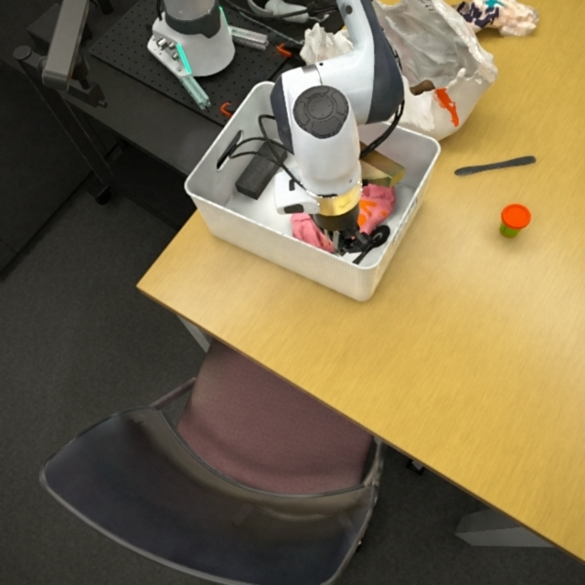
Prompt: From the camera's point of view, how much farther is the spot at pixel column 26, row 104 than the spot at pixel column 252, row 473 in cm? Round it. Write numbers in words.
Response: Eighty-six centimetres

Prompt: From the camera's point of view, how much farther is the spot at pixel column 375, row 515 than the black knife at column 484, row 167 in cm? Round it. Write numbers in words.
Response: Sixty-seven centimetres

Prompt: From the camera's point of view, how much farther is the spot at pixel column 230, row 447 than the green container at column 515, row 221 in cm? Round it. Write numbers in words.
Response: Eighteen centimetres

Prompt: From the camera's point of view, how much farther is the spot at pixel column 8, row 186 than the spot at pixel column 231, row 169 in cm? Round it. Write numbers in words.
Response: One hundred one centimetres

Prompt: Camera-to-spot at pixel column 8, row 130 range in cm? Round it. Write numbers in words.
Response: Two hundred centimetres

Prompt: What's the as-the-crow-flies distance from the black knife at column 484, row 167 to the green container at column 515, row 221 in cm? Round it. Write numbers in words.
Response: Seventeen centimetres

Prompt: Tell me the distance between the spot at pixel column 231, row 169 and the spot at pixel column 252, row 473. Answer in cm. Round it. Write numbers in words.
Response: Sixty-three centimetres

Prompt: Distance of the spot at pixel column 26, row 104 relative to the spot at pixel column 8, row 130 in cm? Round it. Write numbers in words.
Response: Eleven centimetres

